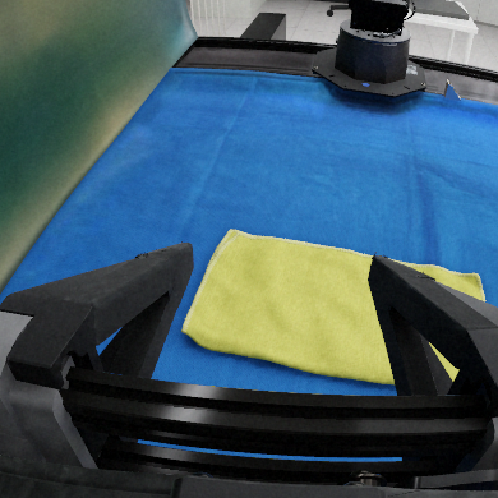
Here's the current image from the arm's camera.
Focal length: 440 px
What's the remaining forward stroke to the yellow towel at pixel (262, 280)? Tell me briefly.
=> Roughly 20.9 cm ahead of the tips.
can u tell if the yellow towel is left or right of gripper
Tell me briefly.
=> Left, I think.
Would a 24 cm advance of the TCP along its approach vector fall short of the spot at pixel (17, 115)?
=> Yes.
